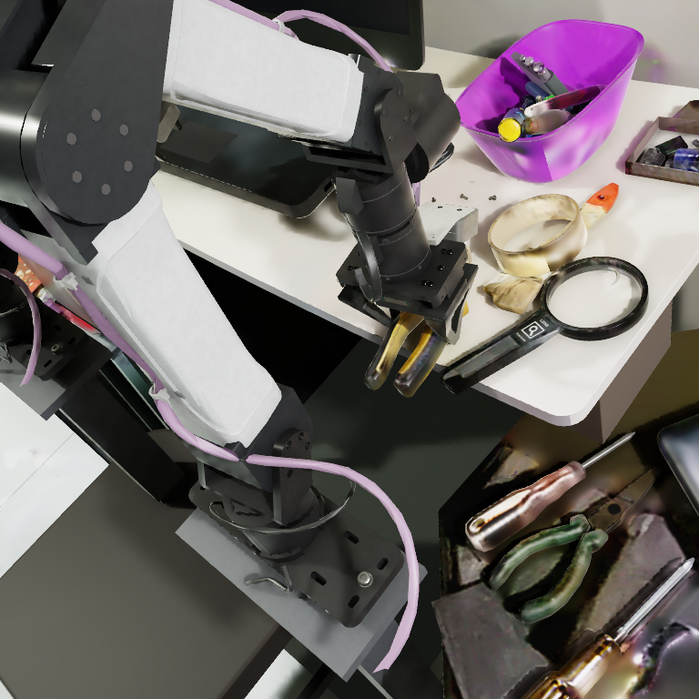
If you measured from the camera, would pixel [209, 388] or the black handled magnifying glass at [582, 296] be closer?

Pixel [209, 388].

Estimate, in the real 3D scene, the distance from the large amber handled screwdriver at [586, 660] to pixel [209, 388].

Approximately 38 cm.

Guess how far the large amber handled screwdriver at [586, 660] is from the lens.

Approximately 61 cm.

